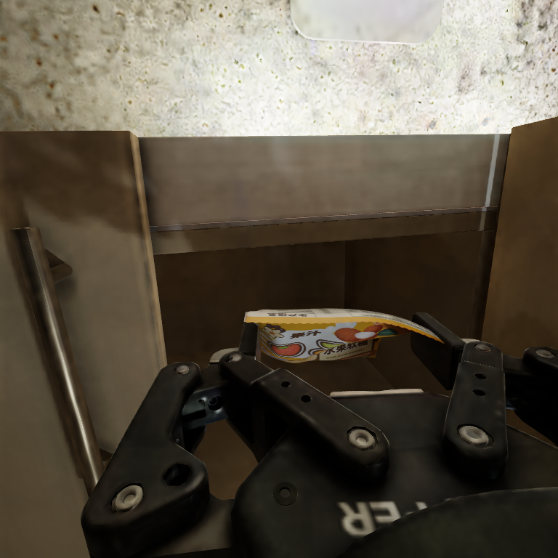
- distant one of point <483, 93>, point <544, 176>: point <483, 93>
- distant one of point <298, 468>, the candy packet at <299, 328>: candy packet at <299, 328>
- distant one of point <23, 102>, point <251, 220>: point <23, 102>
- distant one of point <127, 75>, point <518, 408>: point <127, 75>
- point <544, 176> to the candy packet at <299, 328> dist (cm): 19.2
